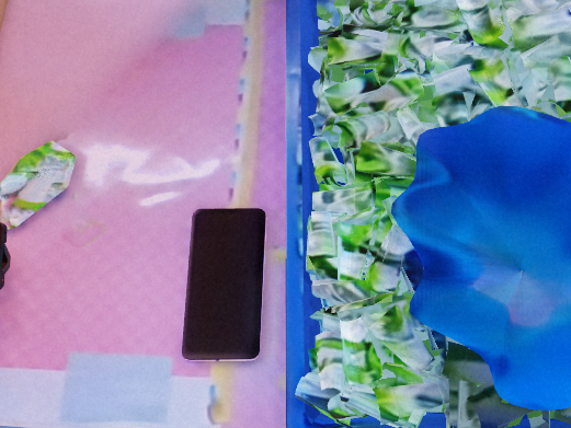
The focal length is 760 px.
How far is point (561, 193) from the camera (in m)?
0.653
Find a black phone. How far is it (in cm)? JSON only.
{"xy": [233, 315], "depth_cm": 78.4}
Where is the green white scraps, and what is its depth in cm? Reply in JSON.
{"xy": [479, 15], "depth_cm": 73.6}
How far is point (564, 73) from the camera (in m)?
0.712
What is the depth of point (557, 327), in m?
0.634
